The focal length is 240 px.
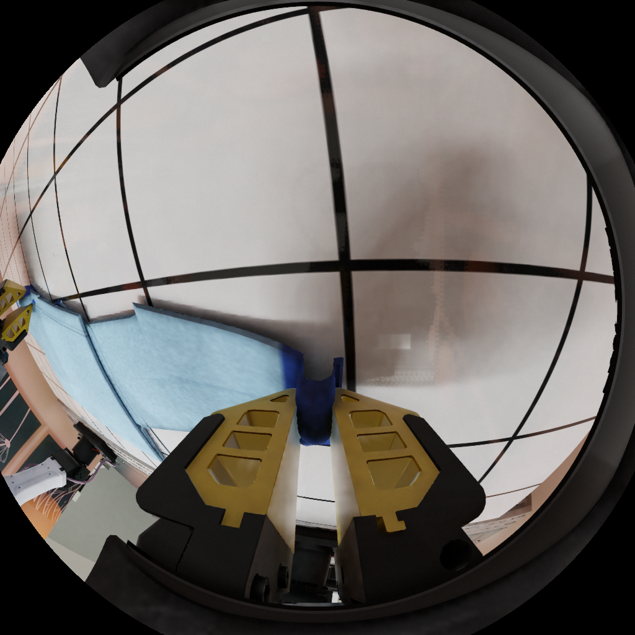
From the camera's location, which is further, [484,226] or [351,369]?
[351,369]

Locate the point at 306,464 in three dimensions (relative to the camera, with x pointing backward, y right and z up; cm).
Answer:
(-14.2, -0.7, -9.9)

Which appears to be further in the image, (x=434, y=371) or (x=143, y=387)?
(x=143, y=387)

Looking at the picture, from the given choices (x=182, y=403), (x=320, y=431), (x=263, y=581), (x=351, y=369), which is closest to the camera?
(x=263, y=581)

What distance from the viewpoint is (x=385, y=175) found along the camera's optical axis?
0.202 feet

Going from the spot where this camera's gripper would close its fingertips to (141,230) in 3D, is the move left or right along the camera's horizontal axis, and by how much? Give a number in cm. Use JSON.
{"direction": "left", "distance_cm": 8.1}

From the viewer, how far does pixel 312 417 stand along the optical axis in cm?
7.1

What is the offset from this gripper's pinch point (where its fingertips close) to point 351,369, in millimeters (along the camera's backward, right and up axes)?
(-3, 14, 12)

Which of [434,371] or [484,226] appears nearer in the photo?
[484,226]

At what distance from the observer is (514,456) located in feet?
0.349

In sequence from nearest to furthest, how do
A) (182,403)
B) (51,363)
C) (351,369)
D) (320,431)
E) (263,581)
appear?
1. (263,581)
2. (320,431)
3. (351,369)
4. (182,403)
5. (51,363)

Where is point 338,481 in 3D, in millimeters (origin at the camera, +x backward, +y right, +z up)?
(-62, 6, -50)

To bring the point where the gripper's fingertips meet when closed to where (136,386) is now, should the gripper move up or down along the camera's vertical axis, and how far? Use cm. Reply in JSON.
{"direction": "down", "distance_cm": 1.8}

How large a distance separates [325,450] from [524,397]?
0.375ft

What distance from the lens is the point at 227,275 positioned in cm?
8.8

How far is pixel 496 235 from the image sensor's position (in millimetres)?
61

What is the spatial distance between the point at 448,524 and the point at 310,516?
10.39 inches

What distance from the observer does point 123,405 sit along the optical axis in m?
0.167

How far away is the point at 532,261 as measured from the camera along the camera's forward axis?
2.38 inches

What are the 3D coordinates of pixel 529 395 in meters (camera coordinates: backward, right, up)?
(-0.084, 0.106, -0.039)

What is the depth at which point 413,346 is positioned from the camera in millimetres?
86

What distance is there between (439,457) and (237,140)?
4.22 inches

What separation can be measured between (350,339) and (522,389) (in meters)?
0.090

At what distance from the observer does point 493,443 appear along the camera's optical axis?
0.339 ft

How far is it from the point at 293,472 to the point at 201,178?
0.105m

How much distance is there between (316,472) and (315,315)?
0.401 ft

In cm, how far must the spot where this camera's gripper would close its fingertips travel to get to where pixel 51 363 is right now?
47.0
